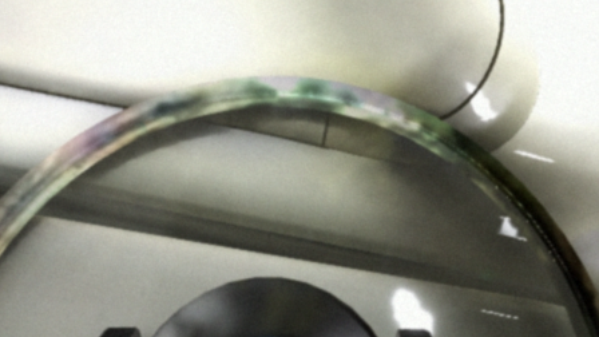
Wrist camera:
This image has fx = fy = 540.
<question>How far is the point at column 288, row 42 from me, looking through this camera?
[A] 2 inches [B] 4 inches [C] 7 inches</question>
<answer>C</answer>
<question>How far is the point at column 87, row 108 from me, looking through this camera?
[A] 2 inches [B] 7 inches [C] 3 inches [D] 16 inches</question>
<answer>B</answer>
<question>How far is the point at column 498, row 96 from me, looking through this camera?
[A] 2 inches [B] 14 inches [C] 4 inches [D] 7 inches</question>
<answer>D</answer>
